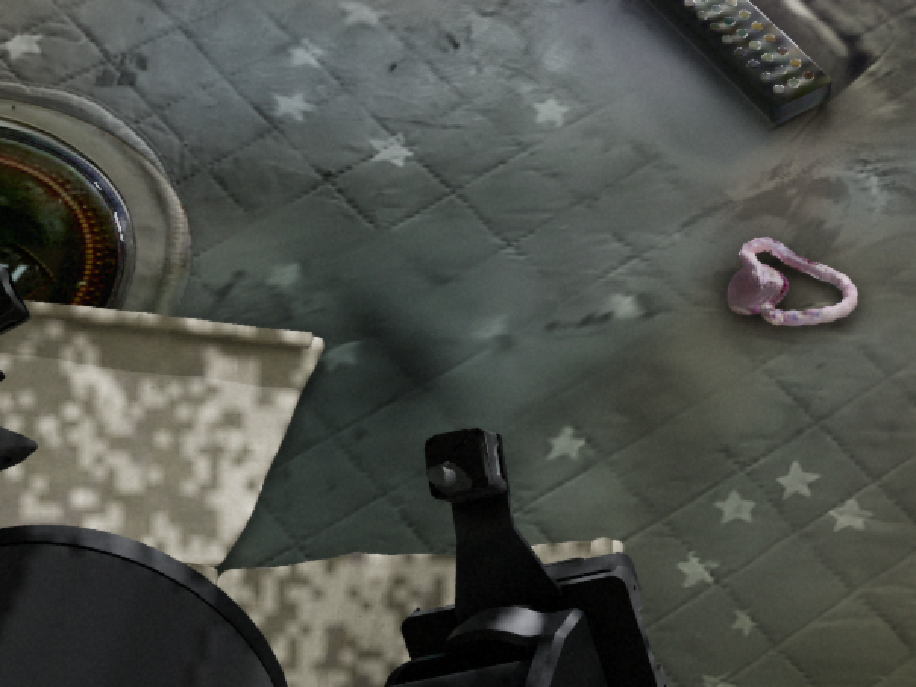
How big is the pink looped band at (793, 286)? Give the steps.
Actual size ≈ 6.7 cm
Edges: (738, 270), (855, 306)
Size in pixels = √((855 − 738)² + (306 − 270)²) = 122 px
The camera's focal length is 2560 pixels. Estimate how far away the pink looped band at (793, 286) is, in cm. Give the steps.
Depth = focal length × actual size / size in pixels = 2560 × 6.7 / 122 = 140.6 cm
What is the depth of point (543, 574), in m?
1.048
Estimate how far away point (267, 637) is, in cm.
122.3
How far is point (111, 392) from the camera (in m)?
1.336
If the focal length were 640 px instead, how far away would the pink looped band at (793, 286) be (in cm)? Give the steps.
Depth = focal length × actual size / size in pixels = 640 × 6.7 / 122 = 35.1 cm
